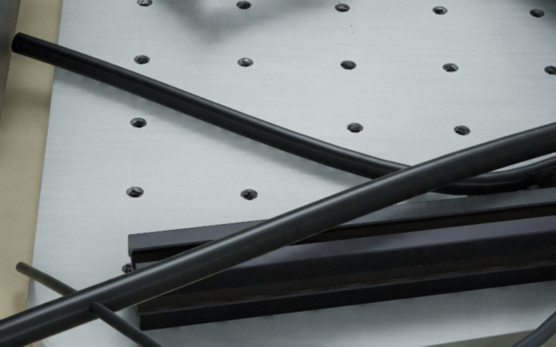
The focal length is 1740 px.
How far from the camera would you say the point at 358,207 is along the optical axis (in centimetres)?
55.4

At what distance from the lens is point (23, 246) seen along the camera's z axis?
0.598 m

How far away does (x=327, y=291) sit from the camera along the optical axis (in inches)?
22.17

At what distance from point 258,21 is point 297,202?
113mm

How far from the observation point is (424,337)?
1.839ft

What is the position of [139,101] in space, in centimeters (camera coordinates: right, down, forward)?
(-5.2, -2.7, 65.1)

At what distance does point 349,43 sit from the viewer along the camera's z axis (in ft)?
2.257

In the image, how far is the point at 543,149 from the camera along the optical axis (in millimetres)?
586

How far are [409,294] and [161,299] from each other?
0.269 ft

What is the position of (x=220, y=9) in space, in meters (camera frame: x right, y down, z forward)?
(-0.023, -0.066, 0.701)

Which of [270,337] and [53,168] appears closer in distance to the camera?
[270,337]

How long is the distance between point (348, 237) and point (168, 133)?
9.8 cm

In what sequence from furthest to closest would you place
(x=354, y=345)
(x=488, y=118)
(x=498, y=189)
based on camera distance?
1. (x=488, y=118)
2. (x=498, y=189)
3. (x=354, y=345)

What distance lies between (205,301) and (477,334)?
8.9 cm

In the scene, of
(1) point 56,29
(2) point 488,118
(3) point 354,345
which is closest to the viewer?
(3) point 354,345

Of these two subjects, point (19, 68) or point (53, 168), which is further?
point (19, 68)

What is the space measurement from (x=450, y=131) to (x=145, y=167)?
115 millimetres

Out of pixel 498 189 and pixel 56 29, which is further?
pixel 56 29

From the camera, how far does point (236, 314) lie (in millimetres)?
560

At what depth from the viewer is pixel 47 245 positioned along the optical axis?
1.921ft

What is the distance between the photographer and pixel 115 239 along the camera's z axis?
59.0 cm

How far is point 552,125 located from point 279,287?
0.360 feet

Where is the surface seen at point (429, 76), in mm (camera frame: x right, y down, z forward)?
(59, -38, 673)
